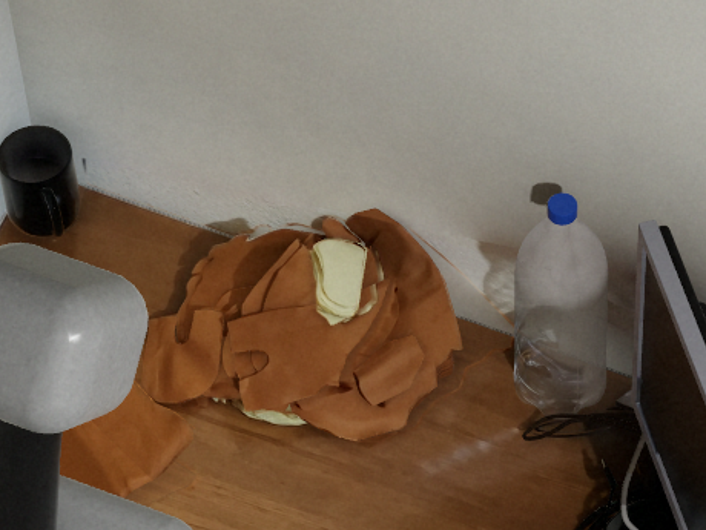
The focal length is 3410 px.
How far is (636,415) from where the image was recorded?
11.831 feet

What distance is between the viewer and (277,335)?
3685 millimetres

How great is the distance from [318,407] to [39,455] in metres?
0.956

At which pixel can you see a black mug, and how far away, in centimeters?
(49, 175), 389.7 centimeters

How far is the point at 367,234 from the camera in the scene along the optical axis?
3.738 metres

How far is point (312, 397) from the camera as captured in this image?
368.4 centimetres

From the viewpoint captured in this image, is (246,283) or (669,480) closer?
(669,480)

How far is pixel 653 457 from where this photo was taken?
3.567 metres

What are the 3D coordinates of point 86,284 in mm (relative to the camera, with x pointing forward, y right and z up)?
(2637, -206, -15)

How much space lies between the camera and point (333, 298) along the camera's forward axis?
12.077 feet

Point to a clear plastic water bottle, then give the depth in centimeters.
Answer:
(542, 314), 353.3 centimeters

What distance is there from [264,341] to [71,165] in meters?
0.316

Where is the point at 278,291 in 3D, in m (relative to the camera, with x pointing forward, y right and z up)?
(3.710, -0.081, -0.028)

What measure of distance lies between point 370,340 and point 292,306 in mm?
93

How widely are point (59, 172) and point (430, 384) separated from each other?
0.482m

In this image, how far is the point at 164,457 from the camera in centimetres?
360.8

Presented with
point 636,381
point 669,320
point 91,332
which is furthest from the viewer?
point 636,381

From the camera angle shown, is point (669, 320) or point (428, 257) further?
point (428, 257)

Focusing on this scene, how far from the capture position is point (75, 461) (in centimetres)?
365.6
